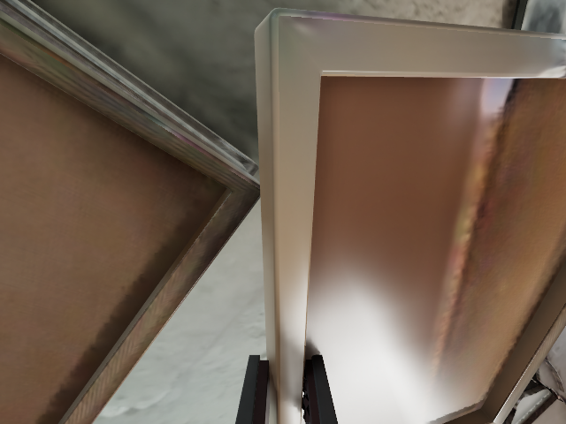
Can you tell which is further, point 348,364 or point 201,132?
point 201,132

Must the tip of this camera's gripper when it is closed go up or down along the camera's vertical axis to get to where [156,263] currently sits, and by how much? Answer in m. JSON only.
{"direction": "up", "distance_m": 0.036}

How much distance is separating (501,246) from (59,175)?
14.6cm

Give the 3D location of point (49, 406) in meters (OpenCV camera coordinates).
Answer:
(-0.102, 0.086, 0.114)

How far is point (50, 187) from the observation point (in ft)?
0.272

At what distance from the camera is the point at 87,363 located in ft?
0.367

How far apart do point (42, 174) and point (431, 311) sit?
0.136 m

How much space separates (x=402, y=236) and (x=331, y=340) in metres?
0.041

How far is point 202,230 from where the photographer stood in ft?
0.321

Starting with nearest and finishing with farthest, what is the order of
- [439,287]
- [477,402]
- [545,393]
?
[439,287] → [477,402] → [545,393]

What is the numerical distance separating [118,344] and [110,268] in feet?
0.112

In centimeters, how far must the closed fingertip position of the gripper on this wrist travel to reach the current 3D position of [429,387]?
7.5

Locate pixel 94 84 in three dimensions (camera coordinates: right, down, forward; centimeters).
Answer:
(-5.1, -3.5, 7.1)

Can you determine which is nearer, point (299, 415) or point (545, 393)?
point (299, 415)

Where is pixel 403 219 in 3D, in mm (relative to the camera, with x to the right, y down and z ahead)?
(33, 2, 71)

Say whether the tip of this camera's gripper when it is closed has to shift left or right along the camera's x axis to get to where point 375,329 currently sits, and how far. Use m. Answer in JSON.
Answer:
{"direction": "right", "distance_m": 0.030}

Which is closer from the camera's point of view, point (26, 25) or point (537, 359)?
point (26, 25)

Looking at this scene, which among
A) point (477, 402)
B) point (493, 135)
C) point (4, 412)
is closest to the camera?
point (493, 135)

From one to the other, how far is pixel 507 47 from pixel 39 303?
0.508 ft

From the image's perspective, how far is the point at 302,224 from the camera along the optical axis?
5.4 cm

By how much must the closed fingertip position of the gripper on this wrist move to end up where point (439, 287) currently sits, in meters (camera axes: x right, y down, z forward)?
(0.052, -0.031, 0.001)

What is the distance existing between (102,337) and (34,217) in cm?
5.7

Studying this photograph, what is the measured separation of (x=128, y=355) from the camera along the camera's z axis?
0.356 feet

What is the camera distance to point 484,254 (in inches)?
3.44

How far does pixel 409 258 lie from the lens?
0.256 ft

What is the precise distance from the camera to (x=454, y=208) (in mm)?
74

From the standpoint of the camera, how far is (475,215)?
78mm
